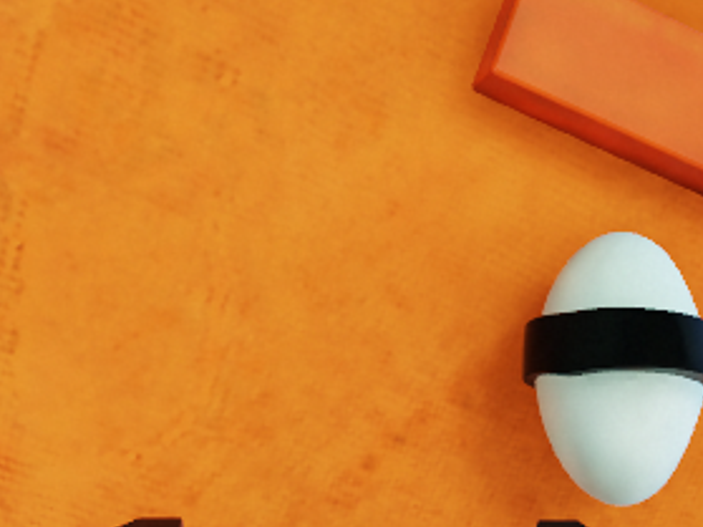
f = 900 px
Ignore everything else; how wide is the white egg? (Unit: centimetres) 3.8 centimeters
